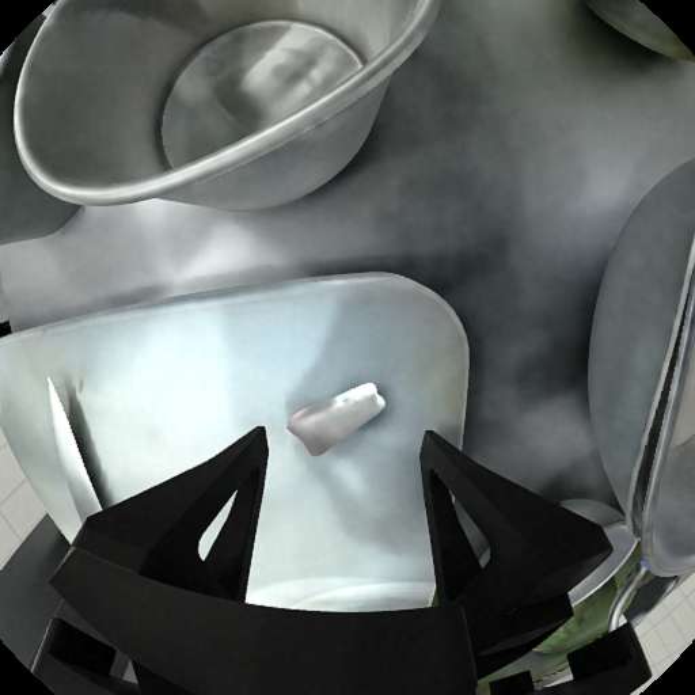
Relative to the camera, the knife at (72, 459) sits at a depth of 12.7 cm.
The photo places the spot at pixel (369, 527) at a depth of 14.9 cm.
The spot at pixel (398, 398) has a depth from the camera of 12.4 cm.
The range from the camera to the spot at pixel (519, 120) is 11.2 cm.
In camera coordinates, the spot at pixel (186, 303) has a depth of 11.2 cm.
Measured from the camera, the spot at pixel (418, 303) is 11.2 cm away.
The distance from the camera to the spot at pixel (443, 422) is 12.8 cm.
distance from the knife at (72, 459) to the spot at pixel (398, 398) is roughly 19.0 cm
